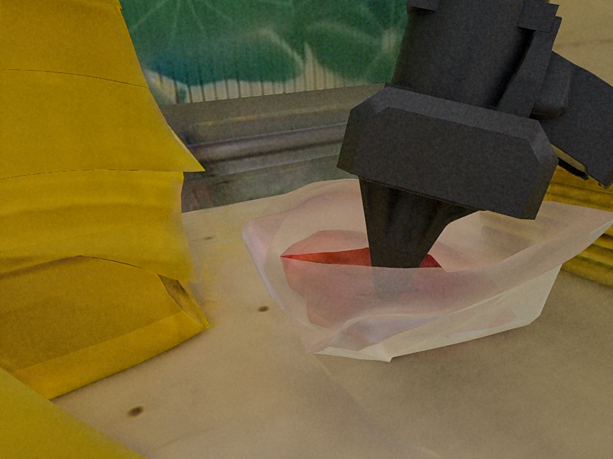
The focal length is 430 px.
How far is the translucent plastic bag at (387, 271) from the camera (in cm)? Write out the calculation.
True size ≈ 14.7 cm
Edge pixels: (252, 258), (551, 288)
Size in the image = √((551 - 252)² + (288 - 258)²) = 301 px
Distance from the camera = focal length · true size / size in the image = 430 · 14.7 / 301 = 21.0 cm
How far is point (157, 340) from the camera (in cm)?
23.8
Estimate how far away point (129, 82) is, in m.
0.201
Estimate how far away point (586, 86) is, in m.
0.170
